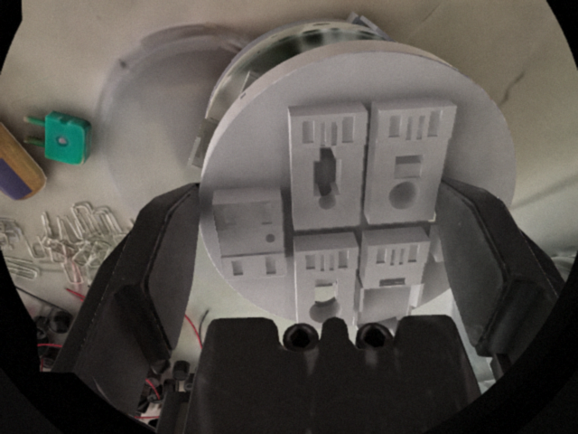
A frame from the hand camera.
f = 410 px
[request] What's the camera's distance to the green plug @ 60,144? Tell me briefly.
[reply] It's roughly 0.181 m from the lens.
[request] What's the camera's distance to pixel 346,193? Tell me briefly.
[reply] It's roughly 0.123 m from the lens.
[request] What's the camera's distance to pixel 406,183? Tell me briefly.
[reply] It's roughly 0.135 m from the lens.
[request] What's the camera's distance to pixel 471,110? Tell me briefly.
[reply] It's roughly 0.119 m from the lens.
[request] What's the camera's distance to pixel 127,384? Tell me briefly.
[reply] It's roughly 0.089 m from the lens.
[request] What's the camera's distance to pixel 333,25? Tell me briefly.
[reply] It's roughly 0.147 m from the lens.
[request] camera to pixel 445,106 distance pls
Tell me briefly.
[reply] Close to 0.109 m.
